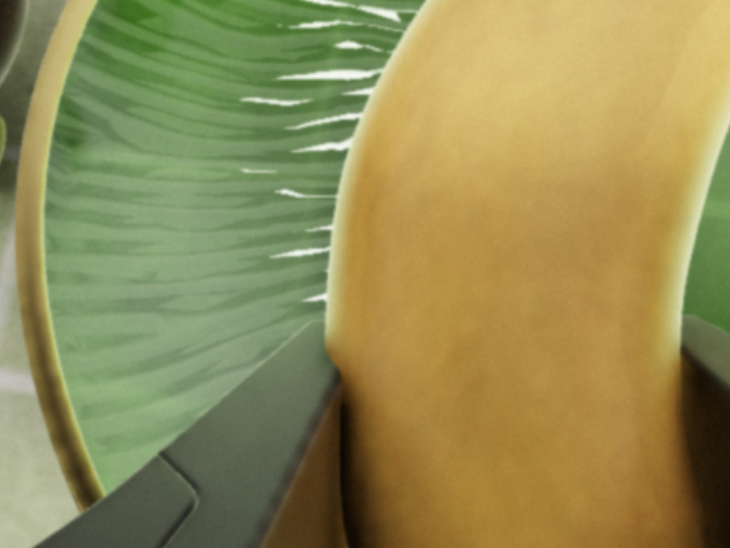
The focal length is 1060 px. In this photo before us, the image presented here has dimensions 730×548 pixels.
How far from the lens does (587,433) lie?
8.4 centimetres

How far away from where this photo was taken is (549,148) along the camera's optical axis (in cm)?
9.0

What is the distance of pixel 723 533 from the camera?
89 mm

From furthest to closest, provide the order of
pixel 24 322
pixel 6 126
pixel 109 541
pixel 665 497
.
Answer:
pixel 6 126 → pixel 24 322 → pixel 665 497 → pixel 109 541

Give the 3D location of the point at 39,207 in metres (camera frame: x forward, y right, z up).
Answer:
(0.128, -0.039, 0.008)

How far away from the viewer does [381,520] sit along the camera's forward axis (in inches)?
3.45

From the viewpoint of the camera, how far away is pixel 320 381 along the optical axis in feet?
0.30

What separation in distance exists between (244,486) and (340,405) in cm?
2.2

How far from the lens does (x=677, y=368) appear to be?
0.302 feet

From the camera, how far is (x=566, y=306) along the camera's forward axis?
8.6 cm

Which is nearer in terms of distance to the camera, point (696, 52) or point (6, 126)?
point (696, 52)

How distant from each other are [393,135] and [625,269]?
0.02m

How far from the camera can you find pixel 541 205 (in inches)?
3.47

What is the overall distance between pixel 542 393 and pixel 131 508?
34 mm

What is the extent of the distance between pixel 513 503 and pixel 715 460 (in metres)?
0.02

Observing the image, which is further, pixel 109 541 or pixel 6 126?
pixel 6 126

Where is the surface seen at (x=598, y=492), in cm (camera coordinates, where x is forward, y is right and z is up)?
(8.3, 1.8, -1.7)

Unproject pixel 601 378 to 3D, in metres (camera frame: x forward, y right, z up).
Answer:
(0.085, 0.019, -0.008)

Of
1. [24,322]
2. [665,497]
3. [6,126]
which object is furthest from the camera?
[6,126]

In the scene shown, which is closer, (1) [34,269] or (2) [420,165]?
(2) [420,165]

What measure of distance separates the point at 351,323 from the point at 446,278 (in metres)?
0.01

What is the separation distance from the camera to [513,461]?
0.272 feet
